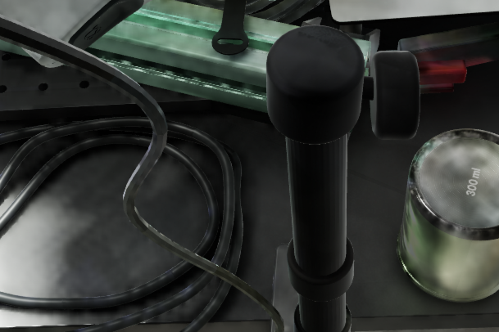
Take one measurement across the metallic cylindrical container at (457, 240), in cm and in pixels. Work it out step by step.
Real size ≈ 9.2 cm
Edge pixels: (457, 129), (457, 302)
Apparent size = 302 − 129 = 173 px
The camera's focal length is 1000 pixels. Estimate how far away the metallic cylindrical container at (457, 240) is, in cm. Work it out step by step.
Distance = focal length × real size / apparent size = 1000 × 9.2 / 173 = 53.2 cm
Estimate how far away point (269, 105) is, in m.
0.34
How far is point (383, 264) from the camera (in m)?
0.53
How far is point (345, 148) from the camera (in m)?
0.36
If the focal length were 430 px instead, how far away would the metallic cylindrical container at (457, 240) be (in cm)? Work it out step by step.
Distance = focal length × real size / apparent size = 430 × 9.2 / 173 = 22.9 cm
